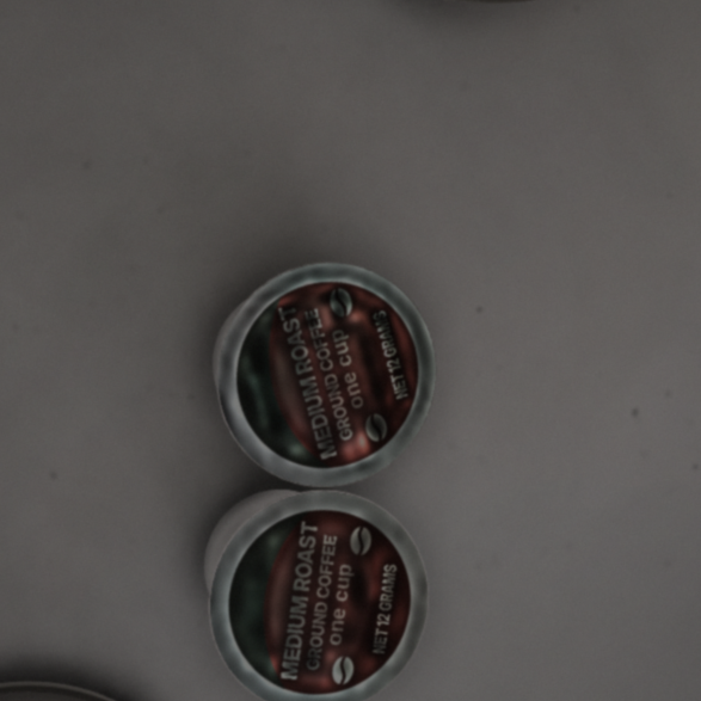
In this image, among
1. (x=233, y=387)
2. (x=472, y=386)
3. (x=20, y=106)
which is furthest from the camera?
(x=472, y=386)

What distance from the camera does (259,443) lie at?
353 millimetres

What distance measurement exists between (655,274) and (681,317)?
0.014m

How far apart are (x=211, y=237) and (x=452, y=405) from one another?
7.5 cm

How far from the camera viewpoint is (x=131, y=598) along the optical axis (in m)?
0.393

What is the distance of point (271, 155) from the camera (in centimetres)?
39.4

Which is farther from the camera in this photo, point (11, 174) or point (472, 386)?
point (472, 386)

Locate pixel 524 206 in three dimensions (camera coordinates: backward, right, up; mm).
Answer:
(-412, 45, 37)

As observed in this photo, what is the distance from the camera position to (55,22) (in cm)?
37.9

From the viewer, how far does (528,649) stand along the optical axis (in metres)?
0.420

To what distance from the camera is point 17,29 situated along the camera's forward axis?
37.7 centimetres

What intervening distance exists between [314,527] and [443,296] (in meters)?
0.080

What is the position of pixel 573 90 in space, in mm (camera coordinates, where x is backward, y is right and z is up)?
(-413, 57, 67)

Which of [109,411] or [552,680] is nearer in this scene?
[109,411]

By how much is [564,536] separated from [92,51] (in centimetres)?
17.2

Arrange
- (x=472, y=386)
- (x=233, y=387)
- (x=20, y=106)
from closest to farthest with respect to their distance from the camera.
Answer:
1. (x=233, y=387)
2. (x=20, y=106)
3. (x=472, y=386)

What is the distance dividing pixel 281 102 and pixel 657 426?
0.430 ft

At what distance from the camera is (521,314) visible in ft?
1.356

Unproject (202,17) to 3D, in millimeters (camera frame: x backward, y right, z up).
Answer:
(-388, -36, 81)

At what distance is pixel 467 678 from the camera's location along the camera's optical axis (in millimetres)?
417

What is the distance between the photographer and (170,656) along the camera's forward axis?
1.302ft

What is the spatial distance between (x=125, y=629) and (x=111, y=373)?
0.207 ft

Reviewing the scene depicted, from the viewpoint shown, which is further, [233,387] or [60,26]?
[60,26]
